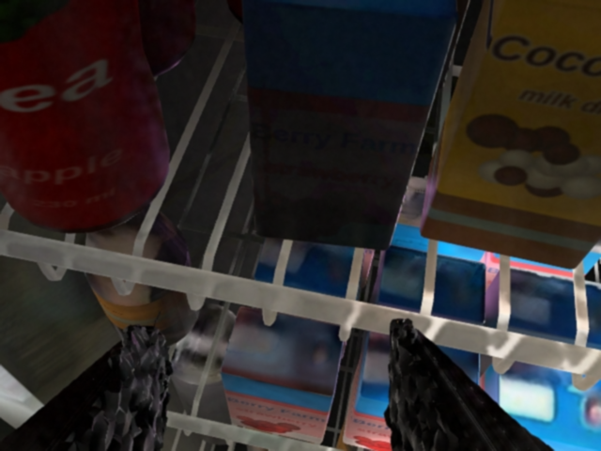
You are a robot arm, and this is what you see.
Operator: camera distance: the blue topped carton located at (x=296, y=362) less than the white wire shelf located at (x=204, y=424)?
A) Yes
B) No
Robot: A
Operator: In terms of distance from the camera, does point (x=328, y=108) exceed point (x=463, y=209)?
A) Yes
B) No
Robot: B
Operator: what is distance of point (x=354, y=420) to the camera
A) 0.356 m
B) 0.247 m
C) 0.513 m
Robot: B
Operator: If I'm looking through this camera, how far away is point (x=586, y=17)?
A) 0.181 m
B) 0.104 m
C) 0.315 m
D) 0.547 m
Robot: B
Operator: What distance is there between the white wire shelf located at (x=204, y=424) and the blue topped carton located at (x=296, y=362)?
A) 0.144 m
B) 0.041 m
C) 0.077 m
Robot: C
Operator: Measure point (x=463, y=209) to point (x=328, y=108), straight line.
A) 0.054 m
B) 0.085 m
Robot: A
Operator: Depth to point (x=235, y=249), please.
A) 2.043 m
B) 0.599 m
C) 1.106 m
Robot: B
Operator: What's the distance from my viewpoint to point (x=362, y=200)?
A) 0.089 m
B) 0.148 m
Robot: B
